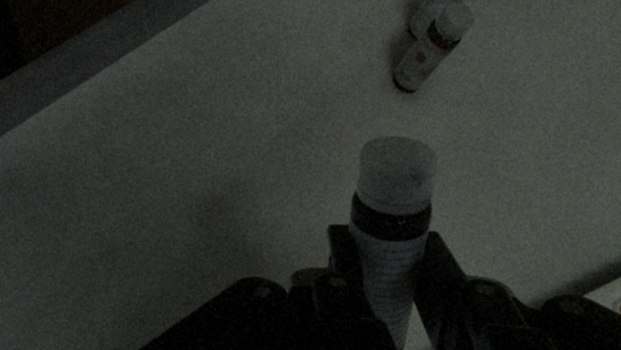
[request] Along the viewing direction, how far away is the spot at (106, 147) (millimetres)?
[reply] 318
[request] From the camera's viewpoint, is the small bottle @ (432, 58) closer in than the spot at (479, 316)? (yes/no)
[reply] No.
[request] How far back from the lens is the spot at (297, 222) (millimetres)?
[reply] 336
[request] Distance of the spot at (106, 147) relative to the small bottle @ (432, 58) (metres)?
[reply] 0.228
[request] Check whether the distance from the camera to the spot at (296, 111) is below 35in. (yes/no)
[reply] Yes.
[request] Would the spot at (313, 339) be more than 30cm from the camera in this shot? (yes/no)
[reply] No.
